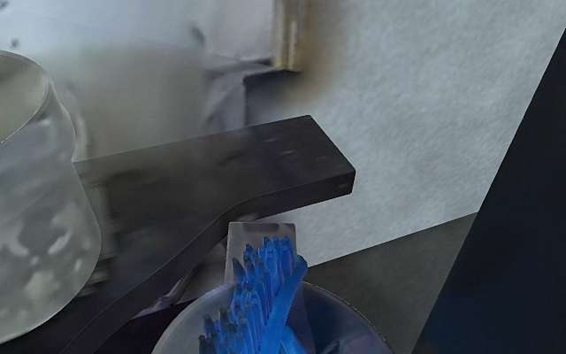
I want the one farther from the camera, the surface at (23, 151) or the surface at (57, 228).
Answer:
The surface at (57, 228) sits farther back.
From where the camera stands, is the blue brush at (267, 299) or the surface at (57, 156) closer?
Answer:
The blue brush at (267, 299) is closest.
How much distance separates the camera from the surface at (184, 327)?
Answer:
Roughly 17 cm.
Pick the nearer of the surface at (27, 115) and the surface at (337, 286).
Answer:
The surface at (27, 115) sits closer.
